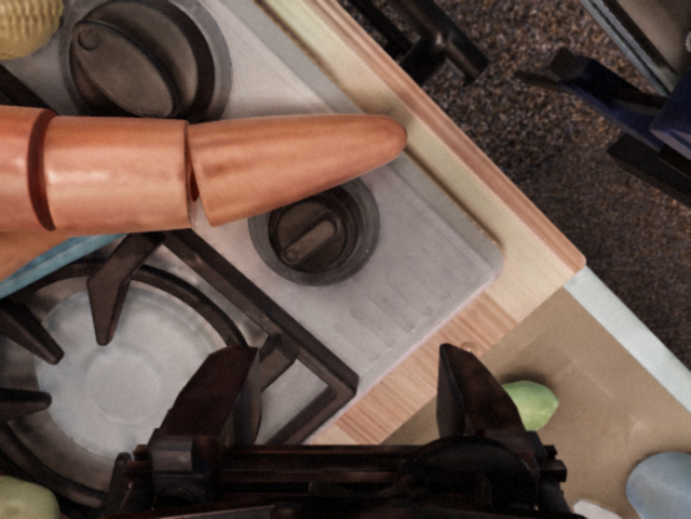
how far till the fingertips are even with the black cylindrical bar at pixel x=444, y=39
Answer: 4.1 inches ahead.
Relative to the gripper, how far over to the left or right is pixel x=299, y=66?
Answer: Maybe 0.6 inches left.
How far must I translate sideways so my jaws align with the black cylindrical bar at pixel x=444, y=39?
Answer: Looks like 1.6 inches right.
I need to center on the large orange carrot at pixel x=53, y=168. Shift left or right?
Answer: From what I can see, left.
How far do I shift left or right to line up with pixel x=213, y=253?
Answer: Should be 1.9 inches left.
Could you estimate how far pixel x=295, y=340 is from the fingertips of the gripper?
Answer: It's 2.1 inches.
how far do the fingers have to go forward to get to the large orange carrot at pixel x=53, y=168
Answer: Approx. 0.4 inches.
